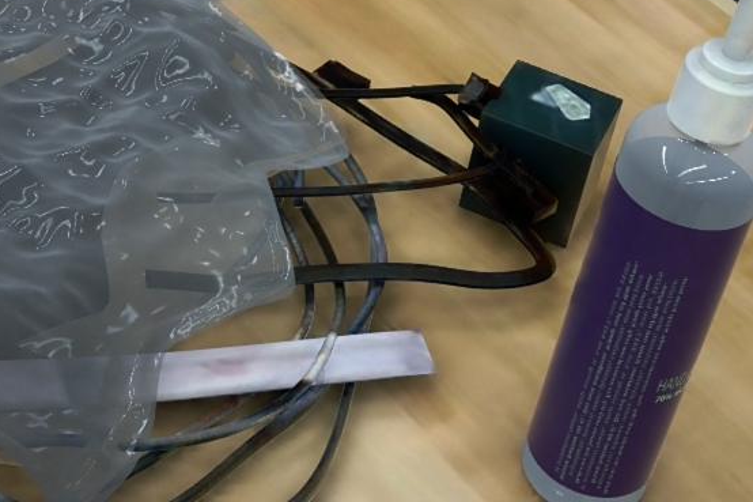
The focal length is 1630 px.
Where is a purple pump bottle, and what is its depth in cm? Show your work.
Pixel: (616, 314)
Edge pixels: (573, 290), (706, 334)
Span in the image = sqrt((706 - 573)^2 + (334 - 290)^2) = 140 px
Physical span ≈ 4.6 cm
Depth = focal length * physical span / span in the image = 1630 * 4.6 / 140 = 53.6 cm
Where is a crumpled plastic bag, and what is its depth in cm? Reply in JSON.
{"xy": [93, 182], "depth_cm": 56.3}
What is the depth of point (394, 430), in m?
0.59
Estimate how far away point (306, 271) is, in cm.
61.7
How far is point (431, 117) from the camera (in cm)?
75.0
